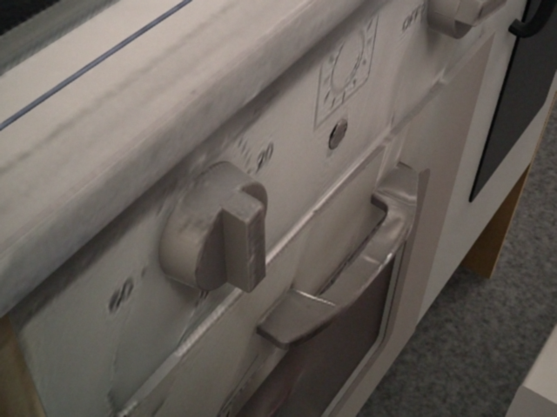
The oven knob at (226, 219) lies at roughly 24 cm from the camera.
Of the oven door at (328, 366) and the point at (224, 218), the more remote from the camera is the oven door at (328, 366).
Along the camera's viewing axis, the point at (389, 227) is 38 cm out.
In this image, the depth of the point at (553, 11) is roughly 59 cm.
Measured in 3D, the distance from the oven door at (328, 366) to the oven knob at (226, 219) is 27 cm.
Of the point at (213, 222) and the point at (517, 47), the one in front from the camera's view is the point at (213, 222).
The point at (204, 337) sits 30 cm from the camera.
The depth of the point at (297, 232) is 34 cm.
